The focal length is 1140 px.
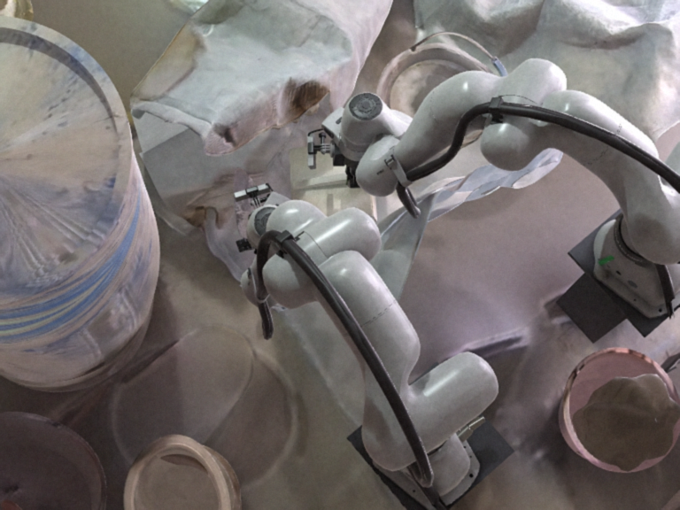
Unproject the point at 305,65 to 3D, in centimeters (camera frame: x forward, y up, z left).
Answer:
(254.6, 42.3, 7.8)

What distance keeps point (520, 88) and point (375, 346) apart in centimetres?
54.8

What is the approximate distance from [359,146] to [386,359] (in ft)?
2.252

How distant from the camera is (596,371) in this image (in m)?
2.708

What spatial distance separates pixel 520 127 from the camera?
6.651 feet

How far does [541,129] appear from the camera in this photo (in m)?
2.025

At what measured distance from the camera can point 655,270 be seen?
2298 millimetres

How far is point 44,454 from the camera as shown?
8.711ft

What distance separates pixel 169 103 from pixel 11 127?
0.562 m

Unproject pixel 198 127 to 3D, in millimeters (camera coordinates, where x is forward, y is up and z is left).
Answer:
(2425, 271, 299)

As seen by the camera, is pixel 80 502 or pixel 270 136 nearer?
pixel 80 502

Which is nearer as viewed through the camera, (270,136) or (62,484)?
(62,484)

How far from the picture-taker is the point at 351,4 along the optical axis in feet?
8.653

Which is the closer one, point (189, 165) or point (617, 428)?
point (617, 428)

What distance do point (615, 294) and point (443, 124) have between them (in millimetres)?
552

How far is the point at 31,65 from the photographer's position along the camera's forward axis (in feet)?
6.524

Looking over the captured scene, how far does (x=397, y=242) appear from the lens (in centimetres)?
248.8
